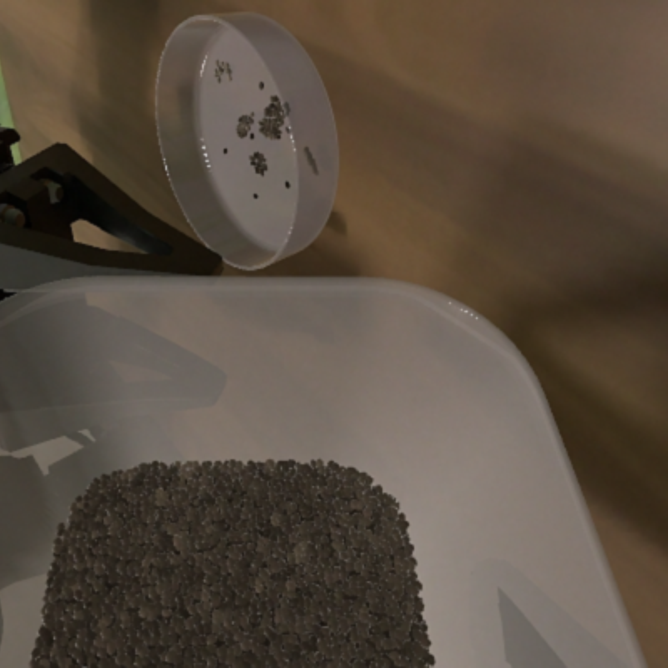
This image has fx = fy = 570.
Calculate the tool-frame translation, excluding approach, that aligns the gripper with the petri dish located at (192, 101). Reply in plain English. Translate 1.8 centimeters to the left and 5.9 centimeters up.
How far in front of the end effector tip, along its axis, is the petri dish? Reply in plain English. About 18.9 centimeters.
